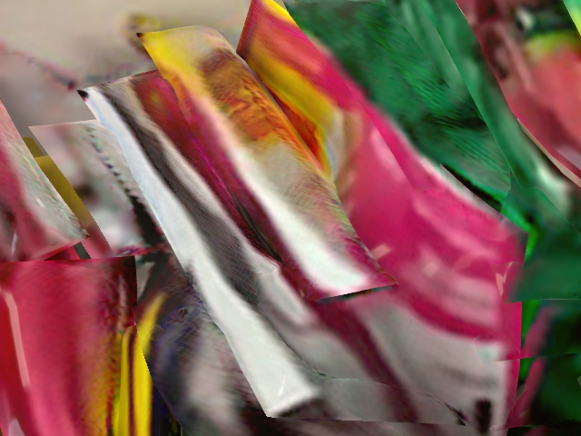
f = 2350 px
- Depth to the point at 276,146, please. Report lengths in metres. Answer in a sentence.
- Relative to the camera, the point at 276,146 sits at a depth of 0.597 metres.
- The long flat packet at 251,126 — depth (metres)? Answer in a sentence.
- The long flat packet at 251,126 is at a depth of 0.604 metres.
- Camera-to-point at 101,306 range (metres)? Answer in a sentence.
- The point at 101,306 appears at a camera distance of 0.565 metres.
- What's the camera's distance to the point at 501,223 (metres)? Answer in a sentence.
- The point at 501,223 lies at roughly 0.553 metres from the camera.
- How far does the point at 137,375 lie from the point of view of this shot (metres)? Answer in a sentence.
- The camera sees the point at 137,375 at a depth of 0.551 metres.
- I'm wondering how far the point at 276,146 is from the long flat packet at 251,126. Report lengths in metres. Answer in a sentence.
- The actual distance between the long flat packet at 251,126 and the point at 276,146 is close to 0.011 metres.
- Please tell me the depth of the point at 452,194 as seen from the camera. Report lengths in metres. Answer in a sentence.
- The distance between the lens and the point at 452,194 is 0.562 metres.
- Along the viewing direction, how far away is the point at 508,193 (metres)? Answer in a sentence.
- Judging by eye, the point at 508,193 is 0.571 metres from the camera.
